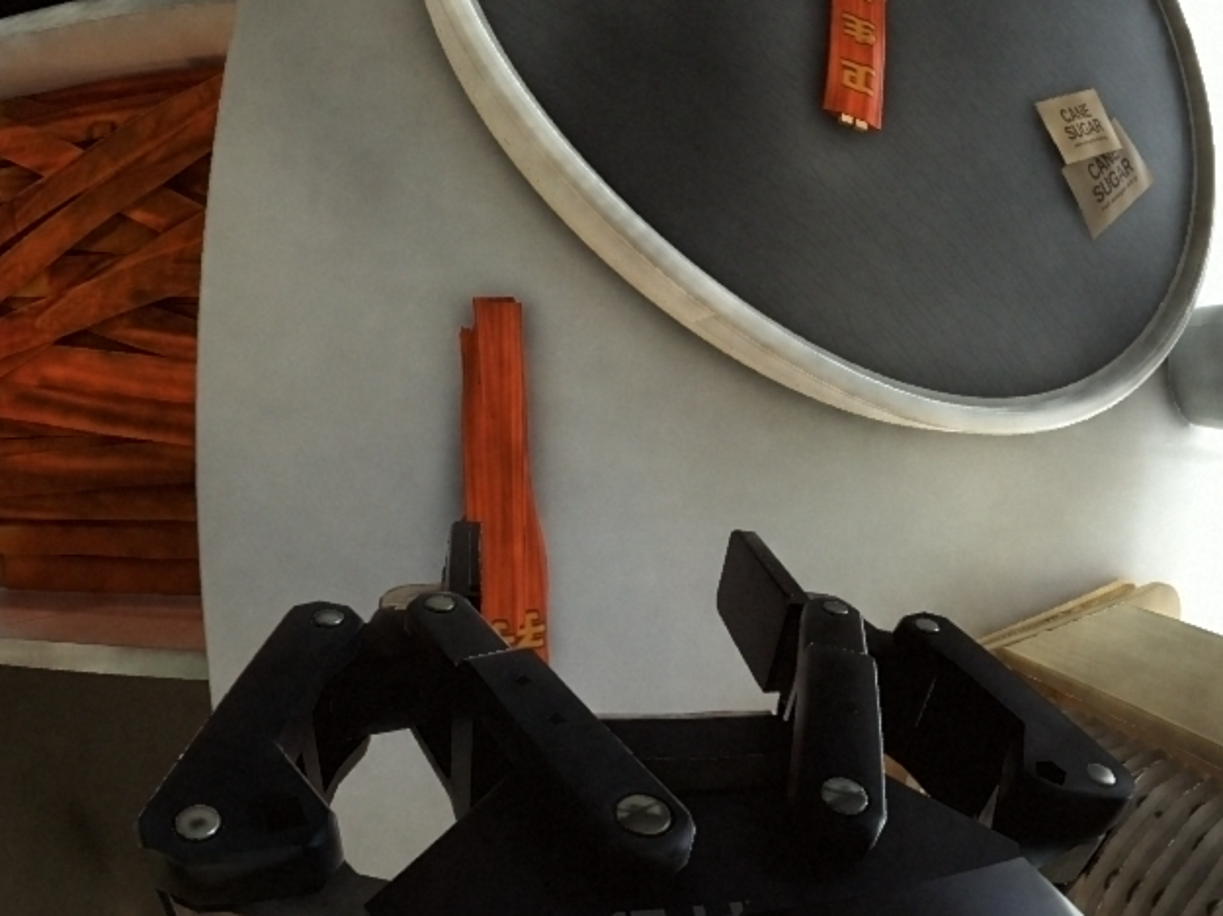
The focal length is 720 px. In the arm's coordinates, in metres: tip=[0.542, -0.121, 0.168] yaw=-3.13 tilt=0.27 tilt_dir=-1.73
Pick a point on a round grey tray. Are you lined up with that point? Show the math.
Round grey tray: pixel (780, 258)
Going straight down, the gripper lands at: (548, 506)
Offset right in the image ~ 0.076 m
Offset up in the image ~ 0.095 m
Image right, in the arm's axes = (cos(yaw), sin(yaw)) = (cos(-3.13), sin(-3.13)) = (-1.000, -0.012)
Image up, in the arm's axes = (-sin(yaw), cos(yaw)) = (0.012, -1.000)
Move = offset right * image right + offset up * image up = 0.076 * (-1.000, -0.012) + 0.095 * (0.012, -1.000) = (-0.075, -0.096) m
Goal = tip + move = (0.542, -0.121) + (-0.075, -0.096) = (0.467, -0.217) m
Distance to move = sqrt((-0.075)**2 + (-0.096)**2) = 0.122 m
Lined up (within 0.02 m)? 0.122 >= 0.02, so no
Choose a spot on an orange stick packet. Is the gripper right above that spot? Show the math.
Orange stick packet: pixel (141, 424)
Going straight down, the gripper lands at: (548, 506)
Offset right in the image ~ -0.210 m
Offset up in the image ~ 0.022 m
Image right, in the arm's axes = (cos(yaw), sin(yaw)) = (cos(-3.13), sin(-3.13)) = (-1.000, -0.012)
Image up, in the arm's axes = (-sin(yaw), cos(yaw)) = (0.012, -1.000)
Move = offset right * image right + offset up * image up = -0.210 * (-1.000, -0.012) + 0.022 * (0.012, -1.000) = (0.210, -0.019) m
Goal = tip + move = (0.542, -0.121) + (0.210, -0.019) = (0.752, -0.140) m
Distance to move = sqrt(0.210**2 + (-0.019)**2) = 0.211 m
Lined up (within 0.02 m)? 0.211 >= 0.02, so no
